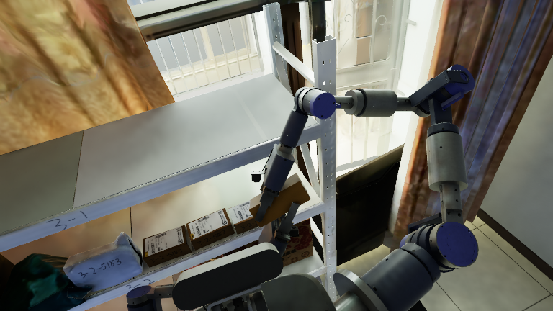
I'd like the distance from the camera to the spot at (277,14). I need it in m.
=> about 1.072 m
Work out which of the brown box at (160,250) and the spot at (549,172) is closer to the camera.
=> the brown box at (160,250)
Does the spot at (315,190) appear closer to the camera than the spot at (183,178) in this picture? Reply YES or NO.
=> NO
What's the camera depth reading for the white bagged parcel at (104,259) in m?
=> about 0.974 m
